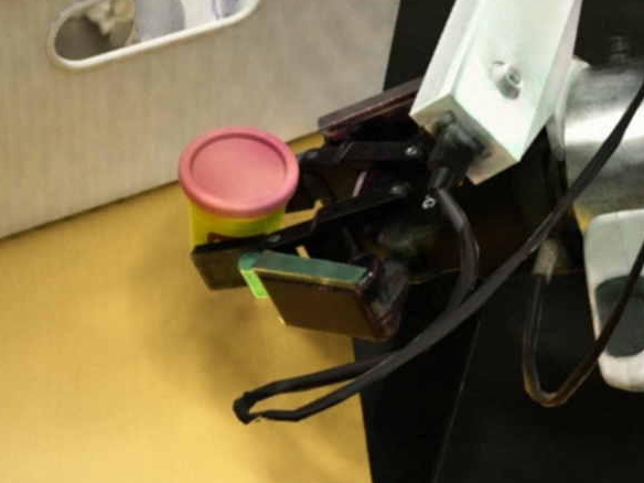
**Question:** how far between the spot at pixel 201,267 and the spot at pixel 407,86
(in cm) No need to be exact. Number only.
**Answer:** 12

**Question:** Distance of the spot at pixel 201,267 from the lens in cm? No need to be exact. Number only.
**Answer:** 84

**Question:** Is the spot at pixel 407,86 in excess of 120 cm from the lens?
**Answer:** No.

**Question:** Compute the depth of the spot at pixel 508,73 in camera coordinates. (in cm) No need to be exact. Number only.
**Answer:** 70

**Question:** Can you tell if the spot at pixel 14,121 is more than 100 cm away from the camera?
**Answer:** No.

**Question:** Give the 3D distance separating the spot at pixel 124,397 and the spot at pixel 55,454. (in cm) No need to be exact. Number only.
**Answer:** 4

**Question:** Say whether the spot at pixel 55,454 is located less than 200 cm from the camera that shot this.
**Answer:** Yes.

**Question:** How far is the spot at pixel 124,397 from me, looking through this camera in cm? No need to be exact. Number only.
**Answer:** 86

